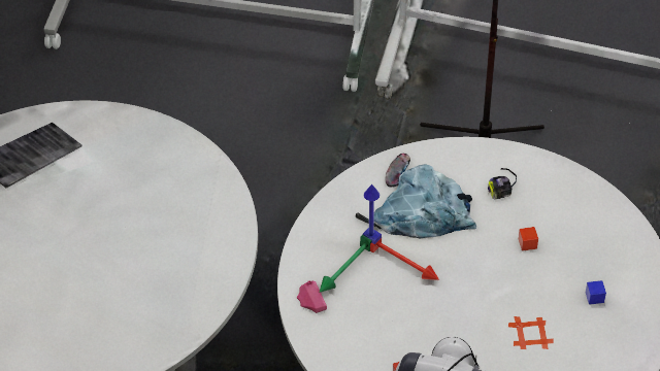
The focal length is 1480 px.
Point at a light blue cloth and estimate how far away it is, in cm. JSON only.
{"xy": [427, 210], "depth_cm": 459.5}
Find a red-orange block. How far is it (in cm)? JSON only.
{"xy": [530, 242], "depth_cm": 452.0}
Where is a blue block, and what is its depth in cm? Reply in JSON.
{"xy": [594, 297], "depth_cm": 438.3}
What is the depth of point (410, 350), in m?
4.307
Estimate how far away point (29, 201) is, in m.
4.696
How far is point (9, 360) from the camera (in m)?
4.295
